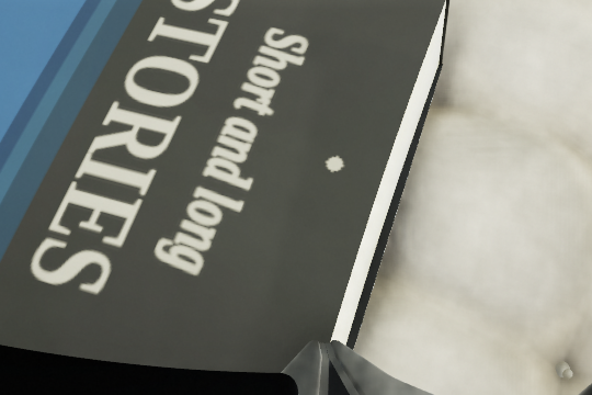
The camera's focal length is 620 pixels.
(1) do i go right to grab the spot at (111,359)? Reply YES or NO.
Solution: NO
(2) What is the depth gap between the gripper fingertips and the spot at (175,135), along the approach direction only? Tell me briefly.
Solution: Approx. 6.6 cm.
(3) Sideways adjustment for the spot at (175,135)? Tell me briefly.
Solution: 3.7 cm left or so.
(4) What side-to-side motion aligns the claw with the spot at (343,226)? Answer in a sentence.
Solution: It's 0.6 cm right.
